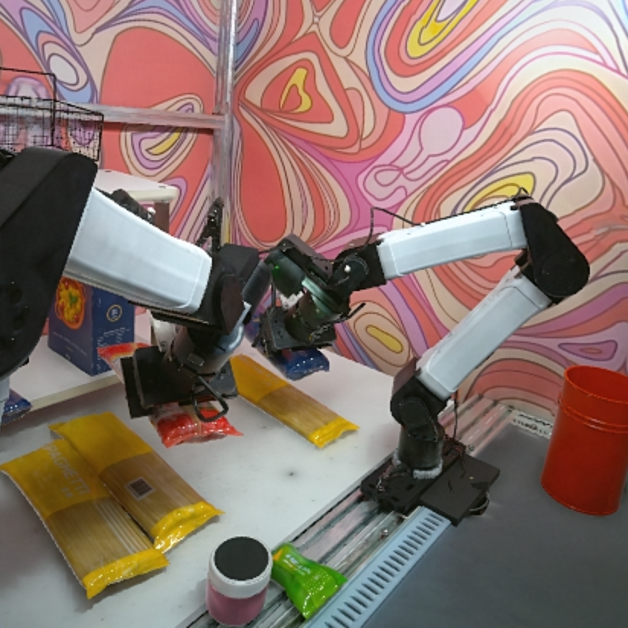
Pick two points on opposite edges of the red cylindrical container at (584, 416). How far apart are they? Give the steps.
Physical size ≈ 20.5 cm
Edge pixels: (576, 511), (610, 370)
Size in the image = √((610 - 576)² + (511 - 370)²) = 145 px
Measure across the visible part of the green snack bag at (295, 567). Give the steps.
Physical size ≈ 7.8 cm
Edge pixels: (276, 548), (326, 598)
Size in the image = √((326 - 276)² + (598 - 548)²) = 71 px
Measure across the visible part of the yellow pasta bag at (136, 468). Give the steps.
Physical size ≈ 7.9 cm
Edge pixels: (111, 492), (155, 452)
Size in the image = √((155 - 111)² + (492 - 452)²) = 59 px
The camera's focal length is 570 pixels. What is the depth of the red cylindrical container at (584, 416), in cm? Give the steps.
Distance = focal length × physical size / size in the image = 570 × 20.5 / 145 = 80.6 cm
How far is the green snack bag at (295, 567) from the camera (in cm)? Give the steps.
Distance = focal length × physical size / size in the image = 570 × 7.8 / 71 = 62.6 cm
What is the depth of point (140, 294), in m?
0.413
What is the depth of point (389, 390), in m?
1.062
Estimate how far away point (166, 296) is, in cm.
43.4
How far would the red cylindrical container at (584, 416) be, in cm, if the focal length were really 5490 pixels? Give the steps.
Distance = focal length × physical size / size in the image = 5490 × 20.5 / 145 = 776.2 cm
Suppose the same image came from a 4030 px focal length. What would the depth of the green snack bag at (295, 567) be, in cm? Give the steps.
Distance = focal length × physical size / size in the image = 4030 × 7.8 / 71 = 442.7 cm
